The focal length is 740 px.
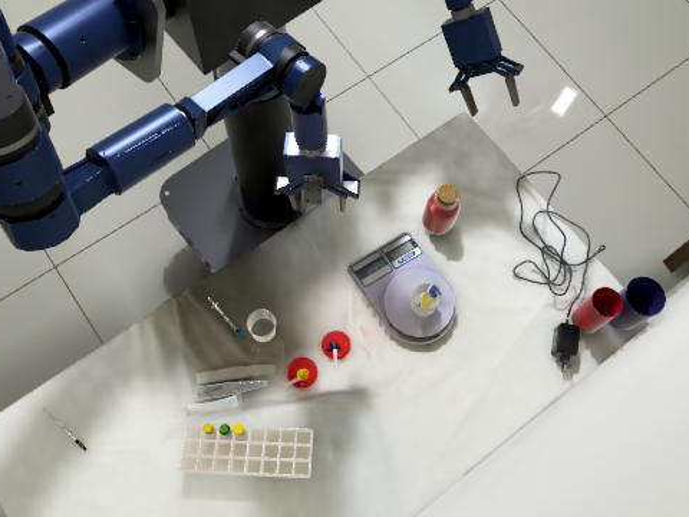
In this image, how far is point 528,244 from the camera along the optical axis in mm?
1588

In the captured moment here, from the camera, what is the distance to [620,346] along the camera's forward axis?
151.5cm

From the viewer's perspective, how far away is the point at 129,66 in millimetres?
1134

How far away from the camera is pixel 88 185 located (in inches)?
31.10

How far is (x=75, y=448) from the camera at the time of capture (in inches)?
55.79

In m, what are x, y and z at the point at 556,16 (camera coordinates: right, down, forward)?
(0.791, -0.903, 2.746)

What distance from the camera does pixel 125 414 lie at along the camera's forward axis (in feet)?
4.729

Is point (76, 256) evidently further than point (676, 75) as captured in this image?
No

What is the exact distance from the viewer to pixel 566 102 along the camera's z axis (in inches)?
103.03

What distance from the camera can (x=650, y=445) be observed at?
17.52 inches

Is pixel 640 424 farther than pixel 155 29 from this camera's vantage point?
No

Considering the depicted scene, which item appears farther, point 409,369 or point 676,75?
point 676,75

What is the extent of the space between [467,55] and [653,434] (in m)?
0.974

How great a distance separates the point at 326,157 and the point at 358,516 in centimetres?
69.9

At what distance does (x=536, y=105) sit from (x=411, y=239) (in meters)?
1.275

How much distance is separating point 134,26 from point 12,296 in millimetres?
1526

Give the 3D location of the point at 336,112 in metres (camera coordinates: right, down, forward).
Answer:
(-0.026, -0.503, 2.572)
